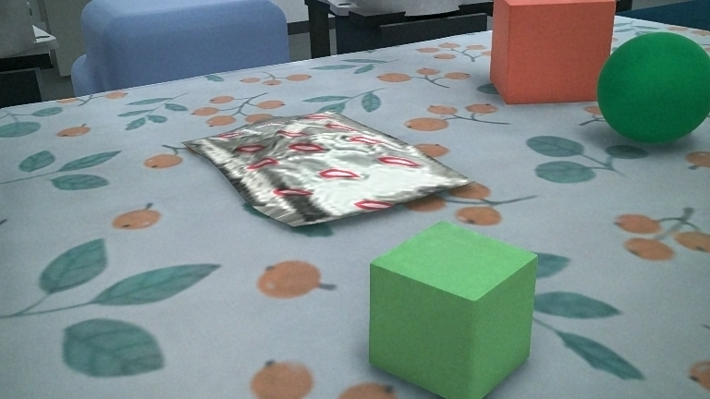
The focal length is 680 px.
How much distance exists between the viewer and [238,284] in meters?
0.271

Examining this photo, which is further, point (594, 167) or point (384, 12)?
point (384, 12)

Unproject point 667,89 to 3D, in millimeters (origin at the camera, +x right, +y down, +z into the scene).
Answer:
(164, -58, 358)

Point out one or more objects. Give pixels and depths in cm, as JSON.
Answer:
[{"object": "small light green cube", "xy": [449, 327], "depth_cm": 19.3}, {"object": "green ball", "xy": [650, 72], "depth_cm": 36.1}, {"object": "silver foil packet", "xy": [264, 159], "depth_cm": 37.0}]

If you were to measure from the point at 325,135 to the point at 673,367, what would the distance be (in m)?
0.238

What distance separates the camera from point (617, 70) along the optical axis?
14.75 inches

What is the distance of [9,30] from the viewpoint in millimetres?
650

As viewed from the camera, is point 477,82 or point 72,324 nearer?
point 72,324

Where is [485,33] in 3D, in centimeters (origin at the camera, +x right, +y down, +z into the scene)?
(13.4, -17.0, 70.0)

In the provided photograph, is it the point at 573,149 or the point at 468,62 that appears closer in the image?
the point at 573,149

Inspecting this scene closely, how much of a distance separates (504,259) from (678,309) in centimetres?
8.3

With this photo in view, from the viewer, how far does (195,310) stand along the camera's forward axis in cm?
25.5

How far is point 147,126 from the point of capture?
462 mm

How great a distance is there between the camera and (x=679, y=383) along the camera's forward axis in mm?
208

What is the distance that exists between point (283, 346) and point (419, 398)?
5.2cm

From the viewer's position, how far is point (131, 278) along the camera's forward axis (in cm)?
27.9

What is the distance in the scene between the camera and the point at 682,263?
0.272 meters

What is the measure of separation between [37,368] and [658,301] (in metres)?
0.217
